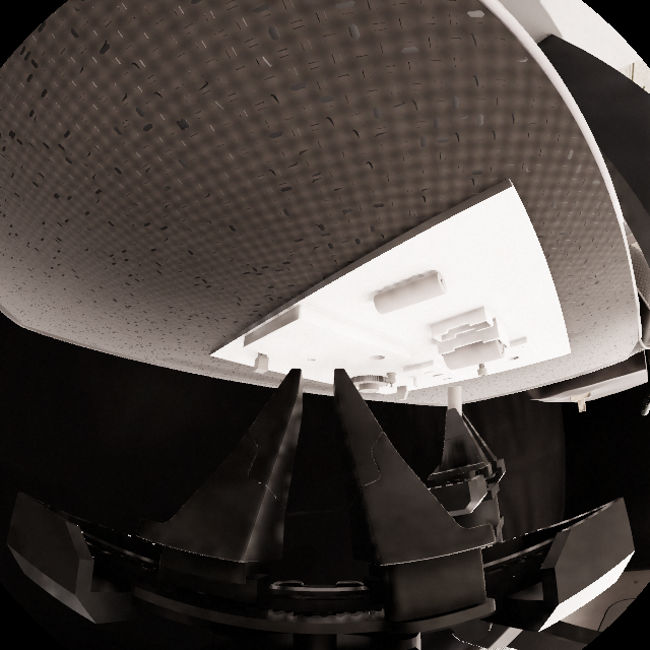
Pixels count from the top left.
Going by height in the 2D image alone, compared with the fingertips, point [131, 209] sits higher.
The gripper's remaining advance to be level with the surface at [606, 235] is 5.9 cm.
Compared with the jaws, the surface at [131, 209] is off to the left.
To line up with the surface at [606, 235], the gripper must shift right.
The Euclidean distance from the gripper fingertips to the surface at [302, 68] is 11.5 cm.
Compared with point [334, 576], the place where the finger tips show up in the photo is higher.
